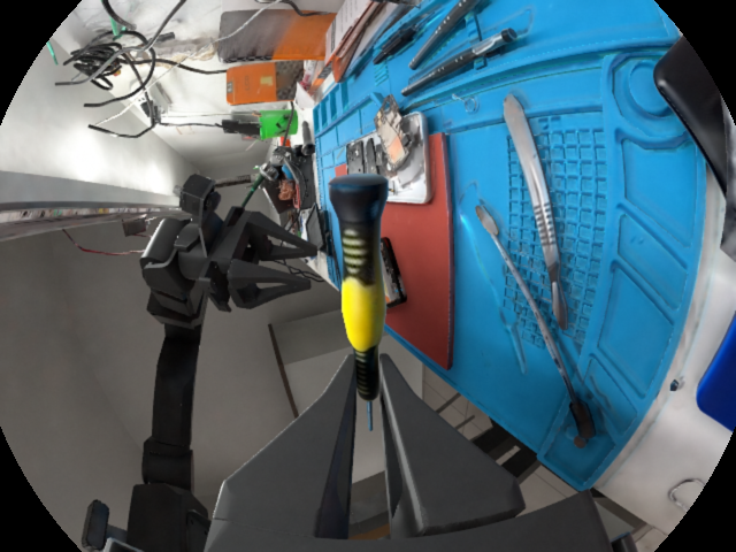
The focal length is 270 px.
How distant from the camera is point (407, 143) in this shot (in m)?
0.20

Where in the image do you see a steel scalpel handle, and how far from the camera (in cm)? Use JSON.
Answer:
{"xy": [544, 201], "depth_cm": 12.3}

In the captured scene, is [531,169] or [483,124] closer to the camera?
[531,169]

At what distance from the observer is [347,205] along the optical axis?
0.07 m

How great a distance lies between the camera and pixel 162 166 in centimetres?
69.8

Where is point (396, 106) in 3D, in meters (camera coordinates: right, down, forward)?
(0.024, -0.143, 0.199)

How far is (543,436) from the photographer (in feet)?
0.47

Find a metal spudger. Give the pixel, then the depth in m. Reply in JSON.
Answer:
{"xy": [583, 421], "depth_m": 0.107}

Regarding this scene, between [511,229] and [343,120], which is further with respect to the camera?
[343,120]

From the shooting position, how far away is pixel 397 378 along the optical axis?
0.08 metres

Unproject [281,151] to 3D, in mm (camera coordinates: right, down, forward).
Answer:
(-182, -262, 515)

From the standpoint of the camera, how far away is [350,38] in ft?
0.73

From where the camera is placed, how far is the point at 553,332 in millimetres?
135

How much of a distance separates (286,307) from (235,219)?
1696 mm

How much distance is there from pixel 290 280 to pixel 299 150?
1.252ft

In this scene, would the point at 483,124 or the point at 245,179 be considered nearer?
the point at 483,124

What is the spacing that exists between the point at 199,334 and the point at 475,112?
0.60 metres

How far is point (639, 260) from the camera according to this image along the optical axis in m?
0.08

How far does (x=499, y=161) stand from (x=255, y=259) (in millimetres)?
267
